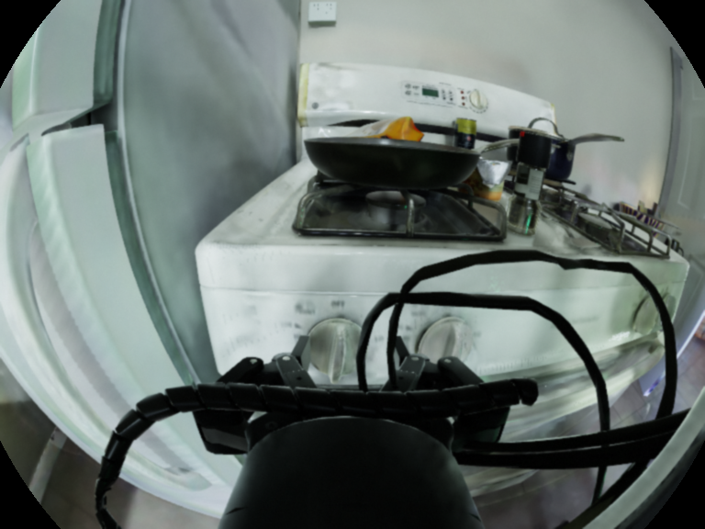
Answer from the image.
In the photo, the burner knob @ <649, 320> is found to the right of the gripper.
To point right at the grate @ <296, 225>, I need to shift 50 mm to the left and 88 mm up.
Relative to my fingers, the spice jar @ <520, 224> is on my right.
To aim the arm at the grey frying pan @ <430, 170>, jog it 69 mm to the right and 137 mm up.
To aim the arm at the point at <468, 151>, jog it 148 mm to the right and 187 mm up.
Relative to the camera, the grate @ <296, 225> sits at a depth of 242 mm.
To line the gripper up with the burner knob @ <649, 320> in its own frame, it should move 415 mm to the right and 19 mm down.
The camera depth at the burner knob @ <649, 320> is 208 mm.
